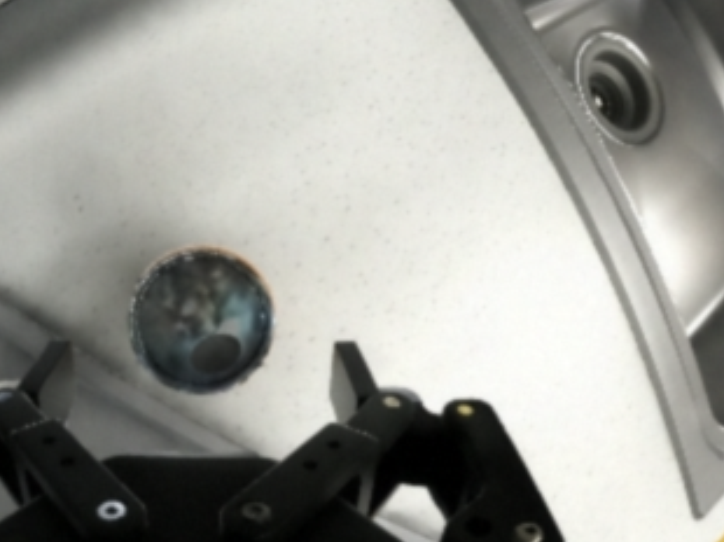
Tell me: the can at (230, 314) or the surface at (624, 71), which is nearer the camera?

the can at (230, 314)

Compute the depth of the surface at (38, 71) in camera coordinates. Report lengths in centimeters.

27.6 cm

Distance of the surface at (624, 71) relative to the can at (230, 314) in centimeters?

54.9 cm

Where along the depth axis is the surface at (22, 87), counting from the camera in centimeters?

27.3 cm

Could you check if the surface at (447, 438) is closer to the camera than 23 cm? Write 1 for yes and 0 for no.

1

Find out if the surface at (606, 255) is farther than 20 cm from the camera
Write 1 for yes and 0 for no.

1

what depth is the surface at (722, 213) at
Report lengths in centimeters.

55.4 cm

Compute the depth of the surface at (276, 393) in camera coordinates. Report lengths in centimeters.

30.5 cm

